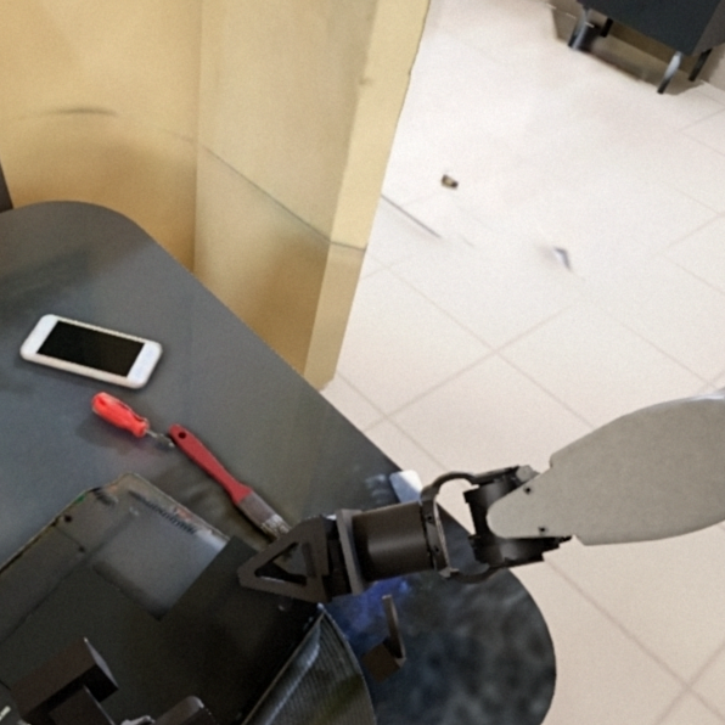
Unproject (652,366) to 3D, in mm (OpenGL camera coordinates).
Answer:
(839, -26, -2276)

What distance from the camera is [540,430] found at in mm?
1992

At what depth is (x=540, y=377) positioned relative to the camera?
2.143 meters

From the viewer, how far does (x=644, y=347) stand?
91.93 inches

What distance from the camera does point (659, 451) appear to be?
52.0 cm

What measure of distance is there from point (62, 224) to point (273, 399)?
40.7 centimetres

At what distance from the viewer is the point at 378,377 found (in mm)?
2012

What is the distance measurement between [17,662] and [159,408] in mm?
326

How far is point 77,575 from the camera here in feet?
1.865

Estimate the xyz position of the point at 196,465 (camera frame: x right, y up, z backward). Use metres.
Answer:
(-0.173, -0.107, -0.738)

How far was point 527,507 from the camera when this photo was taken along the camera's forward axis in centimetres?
53.1

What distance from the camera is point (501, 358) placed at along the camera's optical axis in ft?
7.121

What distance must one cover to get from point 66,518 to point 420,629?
0.337 meters

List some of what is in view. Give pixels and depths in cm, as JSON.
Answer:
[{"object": "white smartphone", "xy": [77, 339], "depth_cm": 81.7}, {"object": "red handled brush", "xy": [246, 500], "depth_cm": 70.8}]
